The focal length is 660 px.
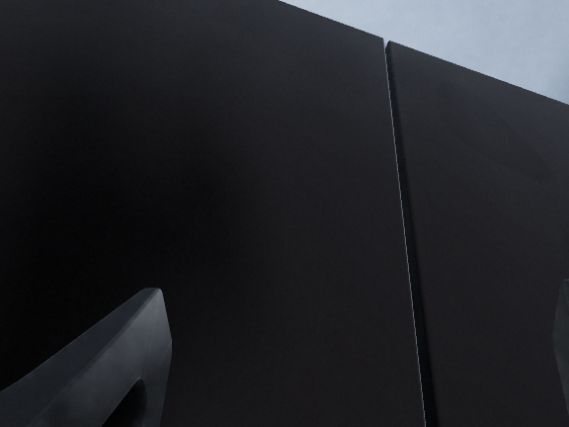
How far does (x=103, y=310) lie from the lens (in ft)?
1.100

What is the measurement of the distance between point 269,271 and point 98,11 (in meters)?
0.342

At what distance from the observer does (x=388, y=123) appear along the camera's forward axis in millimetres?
611

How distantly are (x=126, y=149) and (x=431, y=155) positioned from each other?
0.891 ft

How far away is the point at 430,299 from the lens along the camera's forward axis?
41.8cm

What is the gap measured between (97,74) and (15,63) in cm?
5.6

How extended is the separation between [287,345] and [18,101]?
0.814ft

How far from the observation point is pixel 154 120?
48.6 centimetres

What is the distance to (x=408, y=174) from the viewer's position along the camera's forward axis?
54.2cm

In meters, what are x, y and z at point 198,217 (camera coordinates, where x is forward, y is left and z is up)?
(0.413, 0.051, -0.001)

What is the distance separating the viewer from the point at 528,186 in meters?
0.595

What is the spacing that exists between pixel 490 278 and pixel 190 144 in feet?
0.755

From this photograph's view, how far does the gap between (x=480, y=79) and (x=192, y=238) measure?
0.537 m

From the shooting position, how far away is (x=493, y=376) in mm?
380

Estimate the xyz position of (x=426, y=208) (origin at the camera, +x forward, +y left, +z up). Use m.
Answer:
(0.507, -0.110, 0.005)

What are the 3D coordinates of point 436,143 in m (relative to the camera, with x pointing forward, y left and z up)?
(0.607, -0.142, 0.066)

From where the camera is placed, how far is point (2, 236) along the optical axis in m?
0.354

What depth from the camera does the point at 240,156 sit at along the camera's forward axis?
1.585 ft
